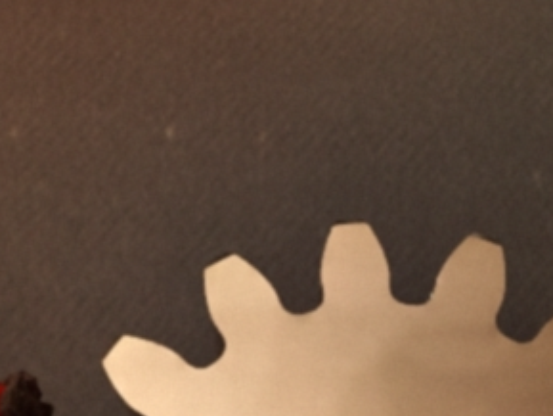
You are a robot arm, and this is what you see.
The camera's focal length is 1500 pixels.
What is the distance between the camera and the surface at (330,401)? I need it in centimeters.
Looks like 9.2 cm.
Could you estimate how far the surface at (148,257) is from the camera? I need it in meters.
Depth: 0.166 m.
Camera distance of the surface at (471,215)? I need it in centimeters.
It's about 16.8 cm away.
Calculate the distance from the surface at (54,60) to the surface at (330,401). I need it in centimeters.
My estimate is 9.1 cm.
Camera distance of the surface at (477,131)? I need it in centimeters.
Close to 17.1 cm.
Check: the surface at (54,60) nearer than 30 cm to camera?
yes
